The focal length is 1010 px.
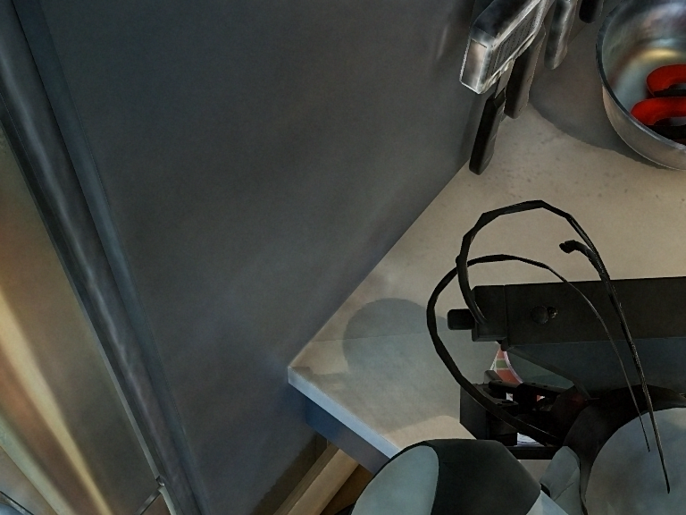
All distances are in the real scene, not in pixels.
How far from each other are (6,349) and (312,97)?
0.21 meters

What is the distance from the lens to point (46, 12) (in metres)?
0.33

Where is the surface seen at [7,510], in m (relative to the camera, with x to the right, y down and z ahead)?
(-0.296, 0.223, 0.891)

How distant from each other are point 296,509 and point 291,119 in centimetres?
63.6

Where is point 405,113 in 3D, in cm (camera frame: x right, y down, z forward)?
(4.4, -10.2, 71.2)

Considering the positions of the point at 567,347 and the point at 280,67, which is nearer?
the point at 280,67

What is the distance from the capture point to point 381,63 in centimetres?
61.7

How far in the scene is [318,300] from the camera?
2.654 ft

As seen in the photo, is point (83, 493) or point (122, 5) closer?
point (122, 5)

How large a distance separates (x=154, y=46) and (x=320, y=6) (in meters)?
0.13

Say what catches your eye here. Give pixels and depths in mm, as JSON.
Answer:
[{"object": "slicing knife", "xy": [495, 106], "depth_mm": 823}, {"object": "timer", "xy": [505, 37], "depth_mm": 660}]

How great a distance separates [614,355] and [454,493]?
0.17 m

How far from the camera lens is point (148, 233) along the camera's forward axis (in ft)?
1.61

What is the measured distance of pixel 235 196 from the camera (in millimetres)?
550

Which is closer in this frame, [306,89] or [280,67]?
[280,67]

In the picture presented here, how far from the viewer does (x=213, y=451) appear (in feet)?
2.67

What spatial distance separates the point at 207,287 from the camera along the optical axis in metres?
0.59

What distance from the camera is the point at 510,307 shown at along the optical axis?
542 mm
